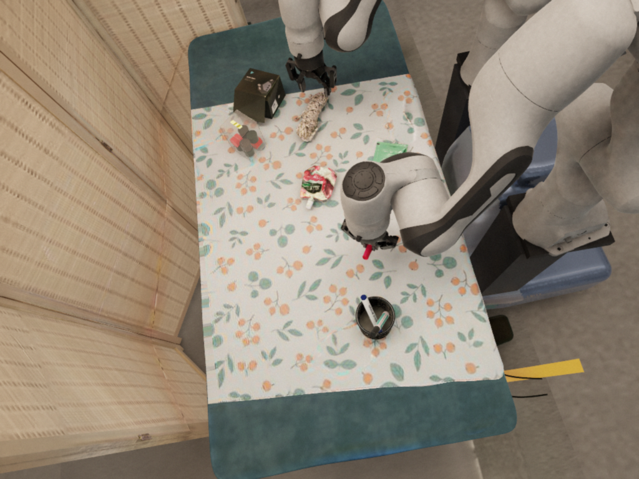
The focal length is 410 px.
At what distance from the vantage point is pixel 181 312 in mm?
1821

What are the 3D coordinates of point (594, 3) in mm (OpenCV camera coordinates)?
(277, -238, 410)

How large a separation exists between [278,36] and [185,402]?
4.136ft

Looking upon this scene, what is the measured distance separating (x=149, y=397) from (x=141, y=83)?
1.199m

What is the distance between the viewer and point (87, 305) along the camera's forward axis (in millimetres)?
1260

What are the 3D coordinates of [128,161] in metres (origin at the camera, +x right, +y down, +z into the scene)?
(-0.620, -0.253, 1.323)

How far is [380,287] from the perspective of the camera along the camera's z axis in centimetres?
104.6

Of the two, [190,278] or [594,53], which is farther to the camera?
[190,278]

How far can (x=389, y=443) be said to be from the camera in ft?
3.009

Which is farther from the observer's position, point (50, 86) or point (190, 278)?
point (190, 278)

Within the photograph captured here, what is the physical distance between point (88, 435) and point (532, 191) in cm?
108.8

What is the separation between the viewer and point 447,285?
102.5 centimetres

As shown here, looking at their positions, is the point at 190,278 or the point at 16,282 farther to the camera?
the point at 190,278

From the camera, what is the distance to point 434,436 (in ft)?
2.985

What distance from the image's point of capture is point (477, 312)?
3.256 ft

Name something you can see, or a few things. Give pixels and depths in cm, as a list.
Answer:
- clear plastic box [253,141]: 119.1 cm
- pouch [324,178]: 114.5 cm
- black cardboard box [252,99]: 121.2 cm

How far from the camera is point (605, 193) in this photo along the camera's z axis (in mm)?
705

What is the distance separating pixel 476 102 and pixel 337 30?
445mm
